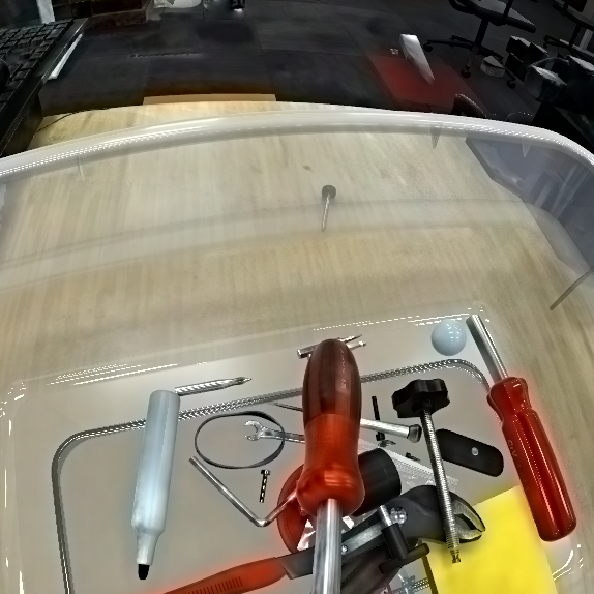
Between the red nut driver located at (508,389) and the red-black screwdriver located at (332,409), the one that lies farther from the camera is the red nut driver.
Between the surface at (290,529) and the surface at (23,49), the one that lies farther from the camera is the surface at (23,49).
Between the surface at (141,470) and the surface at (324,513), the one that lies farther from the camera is the surface at (141,470).
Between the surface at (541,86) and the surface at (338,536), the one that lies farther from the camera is the surface at (541,86).
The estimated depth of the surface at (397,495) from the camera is 8.0 inches.
